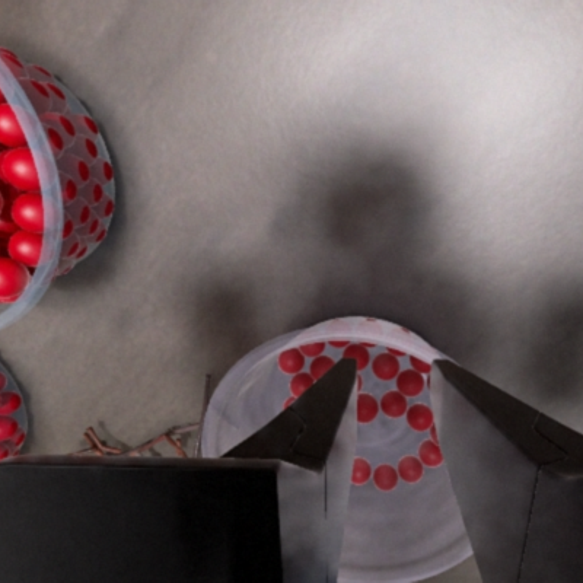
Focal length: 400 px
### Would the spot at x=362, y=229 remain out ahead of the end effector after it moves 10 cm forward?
no

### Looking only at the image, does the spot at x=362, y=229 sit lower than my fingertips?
No.

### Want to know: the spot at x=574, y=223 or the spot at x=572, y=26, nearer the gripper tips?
Looks like the spot at x=574, y=223.

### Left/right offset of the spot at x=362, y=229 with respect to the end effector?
0.7 cm left, more or less.

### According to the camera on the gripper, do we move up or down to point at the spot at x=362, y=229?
That's a move up.

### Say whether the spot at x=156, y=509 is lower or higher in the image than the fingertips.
The spot at x=156, y=509 is lower in the image.

